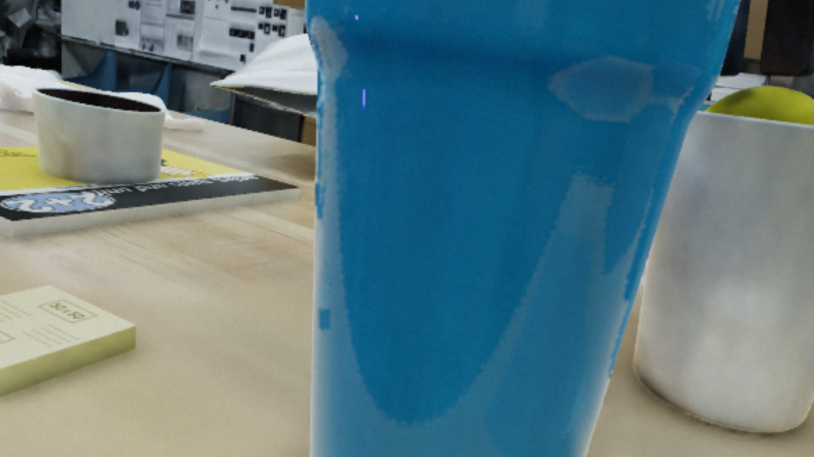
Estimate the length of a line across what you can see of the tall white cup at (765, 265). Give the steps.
Actual span ≈ 11.6 cm
Edges: (716, 424), (809, 125)
Apparent span = √((809 - 716)² + (424 - 125)²) = 313 px
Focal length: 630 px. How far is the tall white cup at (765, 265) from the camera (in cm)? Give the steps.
Distance from the camera = focal length × actual span / apparent span = 630 × 11.6 / 313 = 23.3 cm
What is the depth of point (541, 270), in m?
0.111
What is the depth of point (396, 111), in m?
0.107
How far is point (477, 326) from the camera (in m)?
0.114
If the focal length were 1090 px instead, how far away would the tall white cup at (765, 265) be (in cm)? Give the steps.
Distance from the camera = focal length × actual span / apparent span = 1090 × 11.6 / 313 = 40.4 cm
